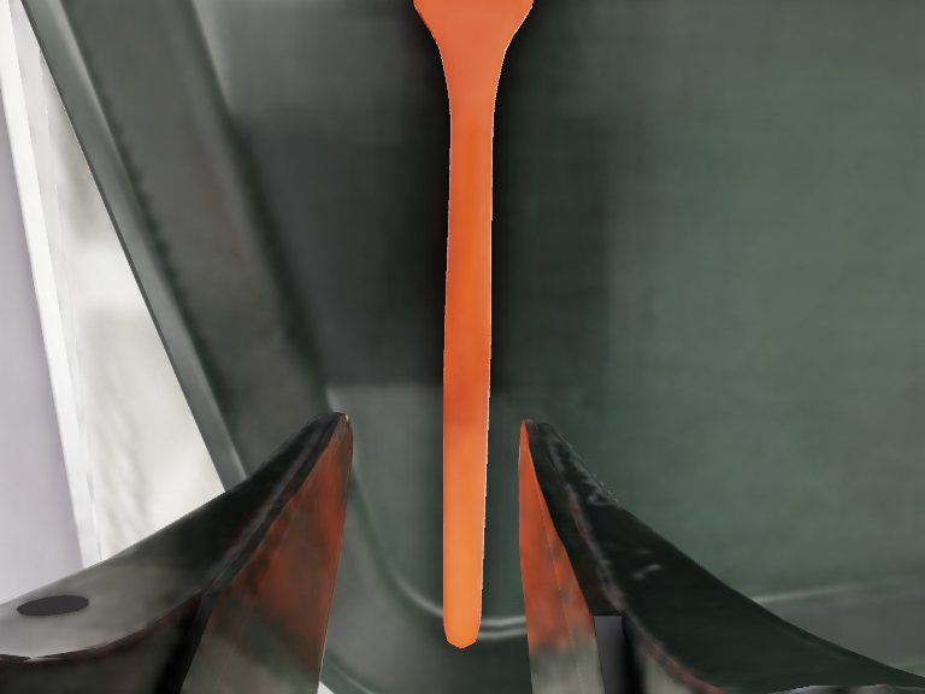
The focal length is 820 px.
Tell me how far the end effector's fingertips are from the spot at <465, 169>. roughly 38 millimetres
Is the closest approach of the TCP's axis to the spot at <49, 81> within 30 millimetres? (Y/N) N.
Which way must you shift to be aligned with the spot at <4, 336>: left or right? I'm going with left.
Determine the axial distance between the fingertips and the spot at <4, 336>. It's 38 millimetres.
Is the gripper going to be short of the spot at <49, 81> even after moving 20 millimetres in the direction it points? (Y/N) Y.
